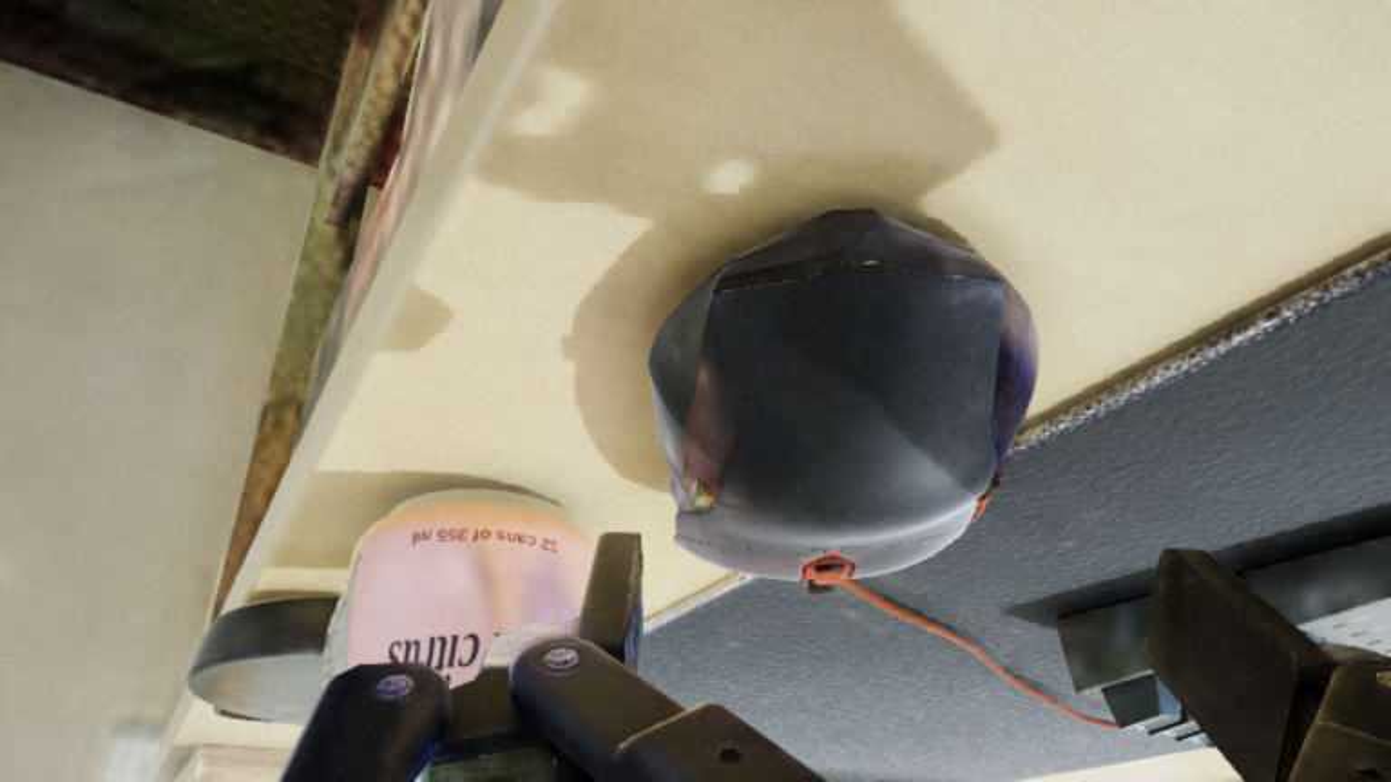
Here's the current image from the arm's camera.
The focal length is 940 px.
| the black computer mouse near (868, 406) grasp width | 6.2cm |
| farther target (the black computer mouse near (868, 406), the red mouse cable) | the red mouse cable |
